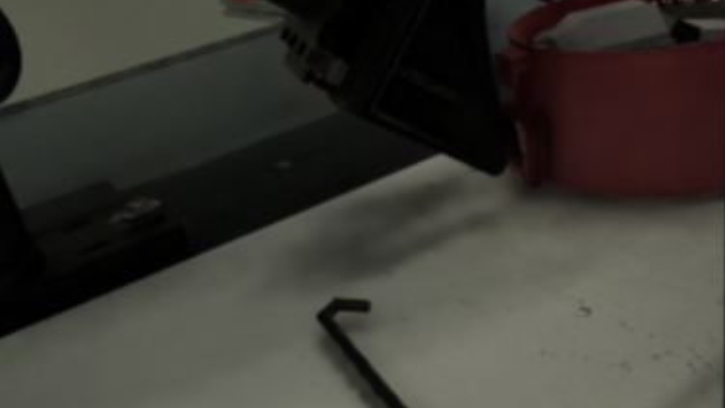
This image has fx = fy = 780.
how far apart the point at (x=542, y=113) and the point at (x=580, y=80)
Give it in cm. Answer: 3.1
which is nearer, the point at (x=236, y=76) or the point at (x=542, y=113) Answer: point at (x=542, y=113)
What's the camera's distance to the point at (x=372, y=134) (cm)? Answer: 50.7
How far away does the point at (x=248, y=115) sit from the point where this was shot (cm)? Answer: 61.8
Give me the range from the camera to the point at (x=6, y=49). Give it in cm. Answer: 35.5
the depth at the point at (x=580, y=80) (cm)? Answer: 33.6
How far away from the viewer does the point at (x=64, y=97) sit (cm)? Answer: 82.4
